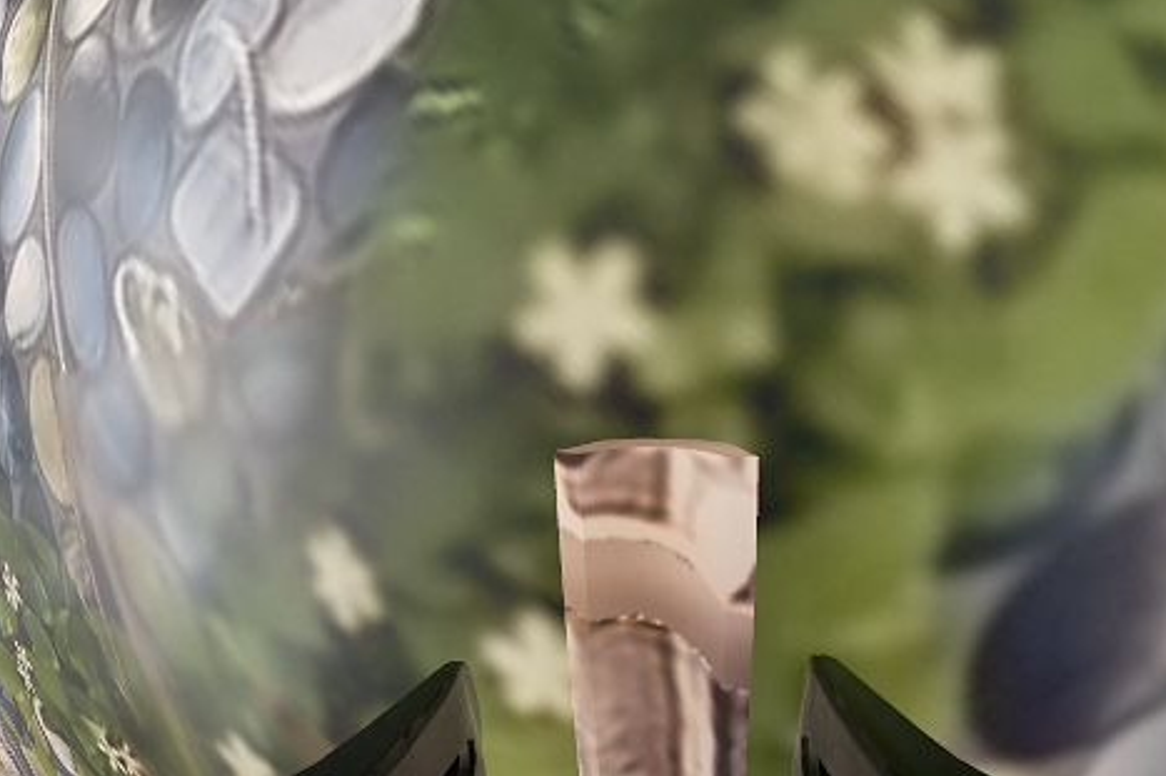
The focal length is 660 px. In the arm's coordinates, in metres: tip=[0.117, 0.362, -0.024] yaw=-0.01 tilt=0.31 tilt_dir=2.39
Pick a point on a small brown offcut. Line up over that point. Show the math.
Small brown offcut: pixel (692, 507)
Spot straight below the gripper: (653, 655)
Gap right in the image ≈ 0.007 m
Gap up in the image ≈ 0.026 m
Image right, in the arm's axes = (cos(yaw), sin(yaw)) = (cos(-0.01), sin(-0.01)) = (1.000, -0.010)
Image up, in the arm's axes = (-sin(yaw), cos(yaw)) = (0.010, 1.000)
Move = gap right × image right + gap up × image up = 0.007 × (1.000, -0.010) + 0.026 × (0.010, 1.000) = (0.007, 0.026) m
Target = tip + move = (0.117, 0.362) + (0.007, 0.026) = (0.124, 0.388) m
Length of the move = √(0.007² + 0.026²) = 0.027 m
Lined up before moving (within 0.02 m)? 0.027 ≥ 0.02, so no
